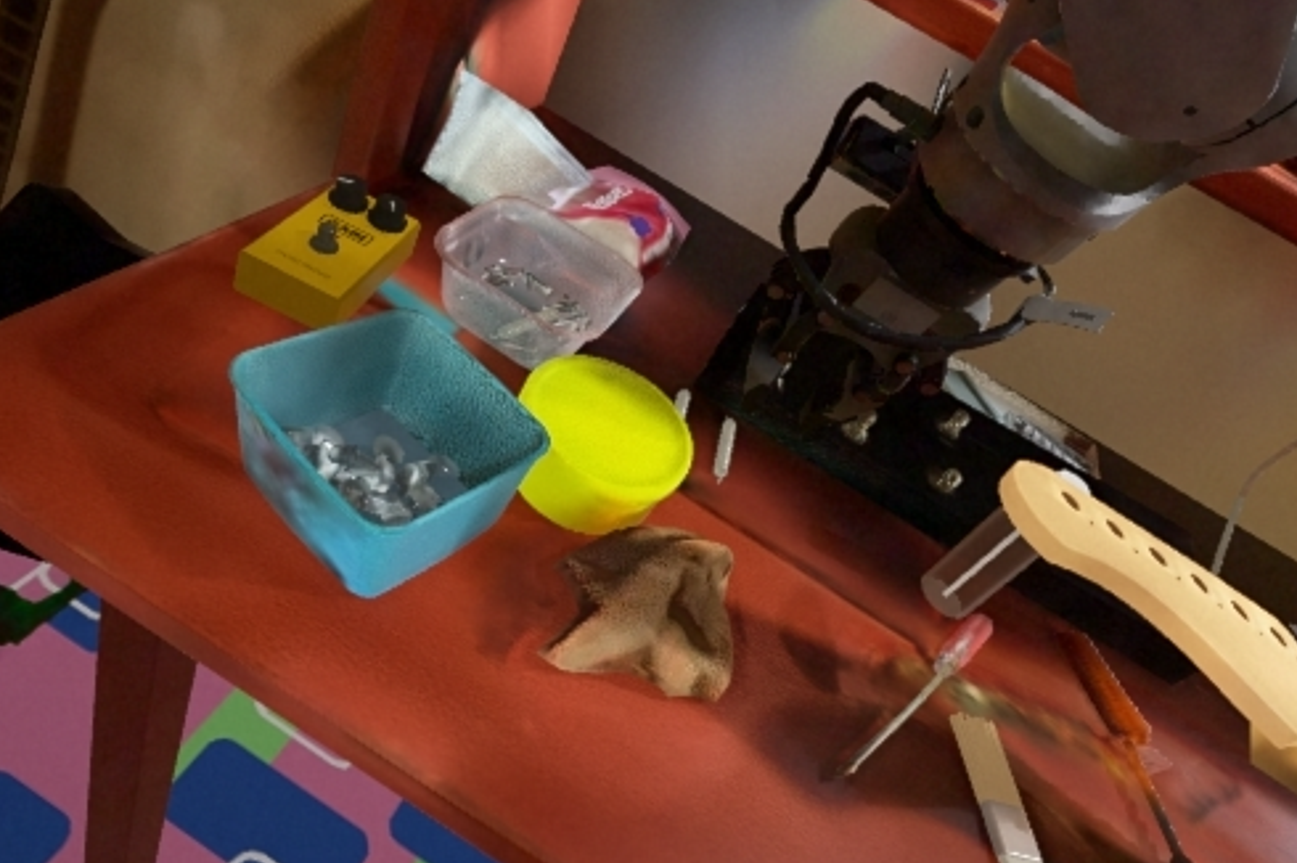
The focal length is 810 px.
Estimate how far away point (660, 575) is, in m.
0.379
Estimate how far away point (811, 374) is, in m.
0.568
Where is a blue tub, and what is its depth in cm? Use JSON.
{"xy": [356, 371], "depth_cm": 39.3}
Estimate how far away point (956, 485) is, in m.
0.540
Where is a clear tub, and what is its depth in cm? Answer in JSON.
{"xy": [517, 242], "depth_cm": 56.0}
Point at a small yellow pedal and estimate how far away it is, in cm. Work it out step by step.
Position in the image: (300, 279)
Opposite edges: (291, 217), (370, 296)
Apparent size = √((370 − 291)² + (296 − 217)²) = 112 px
Physical size ≈ 6.2 cm
Depth = focal length × physical size / apparent size = 810 × 6.2 / 112 = 44.8 cm
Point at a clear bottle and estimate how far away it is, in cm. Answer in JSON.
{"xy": [1001, 559], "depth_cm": 45.0}
